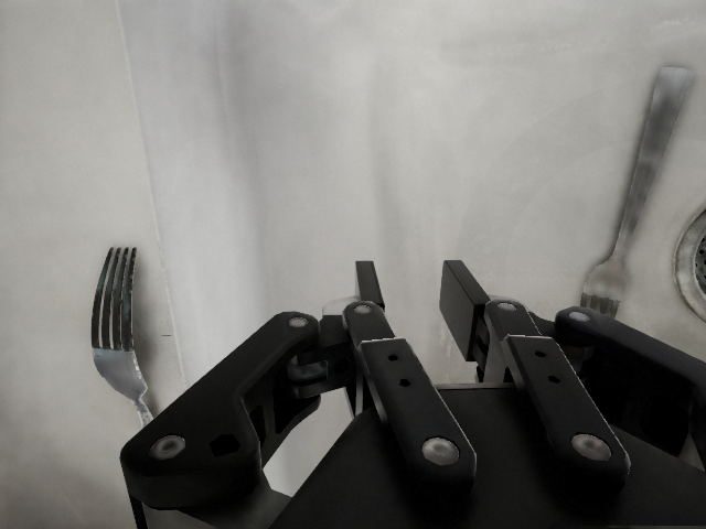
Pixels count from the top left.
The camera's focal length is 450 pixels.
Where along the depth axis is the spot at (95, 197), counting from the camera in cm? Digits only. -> 21.6
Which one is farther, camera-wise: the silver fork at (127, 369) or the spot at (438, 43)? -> spot at (438, 43)
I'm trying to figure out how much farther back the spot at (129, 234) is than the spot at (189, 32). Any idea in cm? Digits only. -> 5.0
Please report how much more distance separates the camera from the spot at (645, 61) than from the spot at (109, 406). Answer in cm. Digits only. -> 4.0
